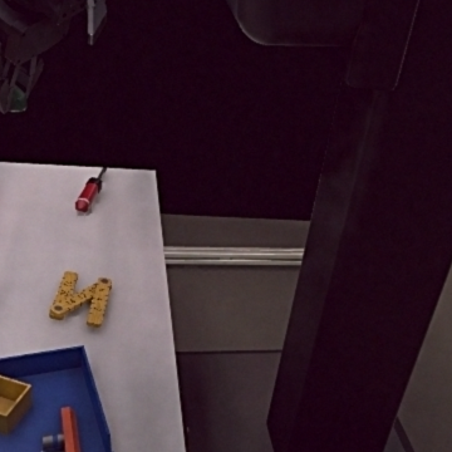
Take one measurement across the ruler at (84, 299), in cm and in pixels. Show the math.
Physical size ≈ 6.8 cm
Edge pixels: (56, 294), (106, 303)
Apparent size = √((106 − 56)² + (303 − 294)²) = 51 px
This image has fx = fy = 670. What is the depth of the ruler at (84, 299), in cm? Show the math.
Depth = focal length × physical size / apparent size = 670 × 6.8 / 51 = 89.3 cm
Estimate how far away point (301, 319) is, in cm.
106.2
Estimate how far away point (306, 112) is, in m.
2.18
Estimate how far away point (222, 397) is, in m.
1.31
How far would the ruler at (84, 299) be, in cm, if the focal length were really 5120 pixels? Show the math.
Depth = focal length × physical size / apparent size = 5120 × 6.8 / 51 = 682.7 cm
